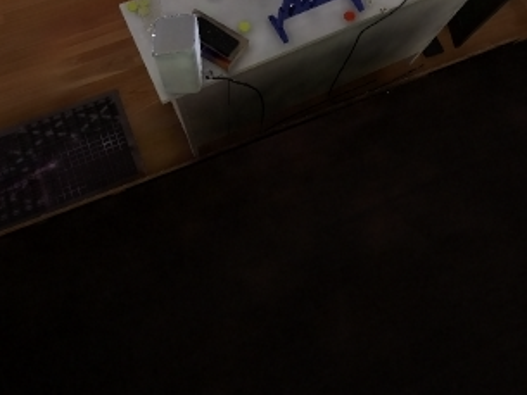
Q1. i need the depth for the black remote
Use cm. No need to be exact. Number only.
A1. 101

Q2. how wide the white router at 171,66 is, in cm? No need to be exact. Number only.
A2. 10

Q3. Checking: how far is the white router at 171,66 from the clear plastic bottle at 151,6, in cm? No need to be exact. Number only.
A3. 20

